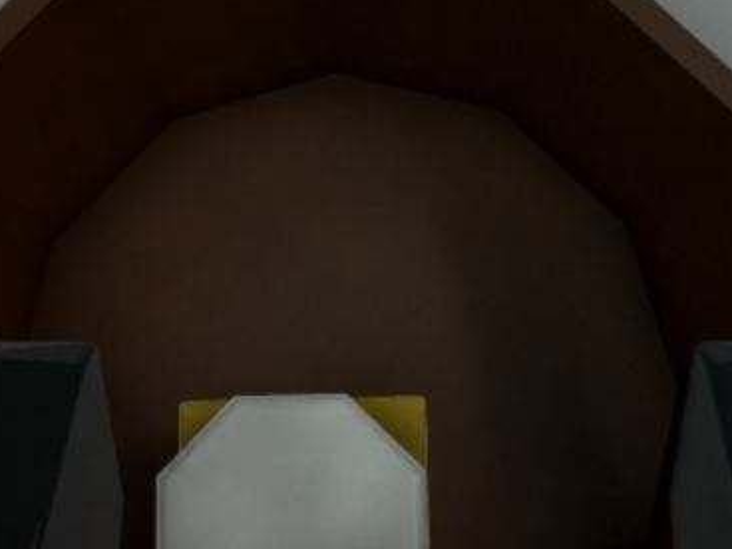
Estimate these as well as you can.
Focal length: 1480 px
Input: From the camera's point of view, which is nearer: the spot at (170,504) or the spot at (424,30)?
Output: the spot at (170,504)
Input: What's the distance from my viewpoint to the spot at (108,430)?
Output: approximately 9.7 cm
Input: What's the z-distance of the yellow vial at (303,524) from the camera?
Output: approximately 10.3 cm
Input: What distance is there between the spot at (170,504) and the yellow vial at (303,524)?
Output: approximately 0.9 cm
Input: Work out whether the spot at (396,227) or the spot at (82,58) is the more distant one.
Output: the spot at (396,227)
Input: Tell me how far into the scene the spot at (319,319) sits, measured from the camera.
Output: approximately 17.1 cm
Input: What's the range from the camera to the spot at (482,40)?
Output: approximately 15.8 cm
